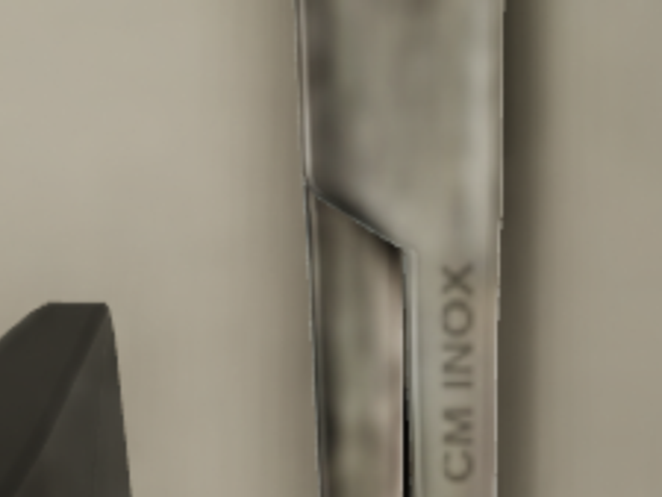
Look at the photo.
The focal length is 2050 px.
Along the viewing direction, how far away is the steel scissors at (372, 92)? No need to be exact. Don't use digits.
=> eleven centimetres
In this picture, how far from the camera is the point at (225, 210)? No need to be exact. Don't use digits.
=> twelve centimetres
I need to know which of the point at (83, 477) and the point at (180, 201) is farther from the camera.
=> the point at (180, 201)
Looking at this photo, is the point at (95, 324) farther from the camera than the point at (113, 130)? Write 1 for yes and 0 for no.
=> 0
The point at (245, 286) nearer to the lens than the point at (39, 392)? Write 1 for yes and 0 for no.
=> 0
How far off is the point at (95, 324) from the point at (245, 286)? No need to be exact. Don't use digits.
=> four centimetres
